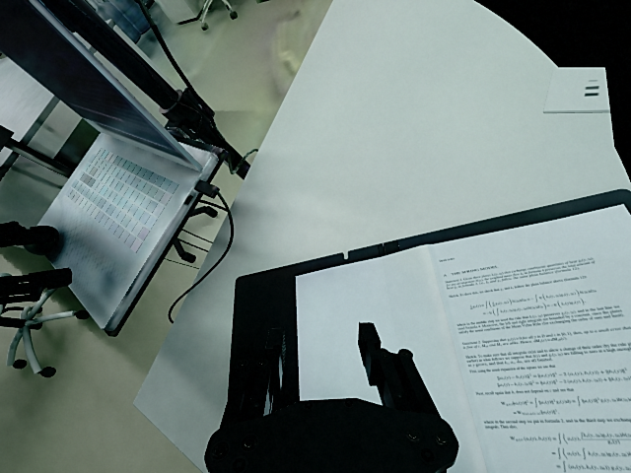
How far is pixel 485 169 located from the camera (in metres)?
0.363

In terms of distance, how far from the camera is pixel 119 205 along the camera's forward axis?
0.438 meters

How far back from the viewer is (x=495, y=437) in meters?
0.253

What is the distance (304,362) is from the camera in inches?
14.11

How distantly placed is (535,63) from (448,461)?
504 millimetres

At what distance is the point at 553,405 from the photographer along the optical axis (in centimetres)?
24.7

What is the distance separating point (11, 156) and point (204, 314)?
145.1 centimetres

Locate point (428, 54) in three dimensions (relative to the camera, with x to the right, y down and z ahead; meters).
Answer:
(0.191, -0.307, 0.480)

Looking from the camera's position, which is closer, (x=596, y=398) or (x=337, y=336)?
(x=596, y=398)

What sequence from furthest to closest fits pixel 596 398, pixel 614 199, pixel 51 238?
1. pixel 51 238
2. pixel 614 199
3. pixel 596 398

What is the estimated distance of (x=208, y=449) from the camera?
0.101 meters

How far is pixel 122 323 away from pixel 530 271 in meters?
0.491

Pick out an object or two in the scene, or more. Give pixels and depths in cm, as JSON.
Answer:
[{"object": "laptop", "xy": [140, 209], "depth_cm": 41.1}]

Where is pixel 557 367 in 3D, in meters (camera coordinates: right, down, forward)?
(0.218, 0.118, 0.256)

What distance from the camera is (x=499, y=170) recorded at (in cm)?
35.5

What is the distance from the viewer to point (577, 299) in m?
0.270

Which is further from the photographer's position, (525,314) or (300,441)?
(525,314)

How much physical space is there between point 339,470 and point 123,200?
18.81 inches
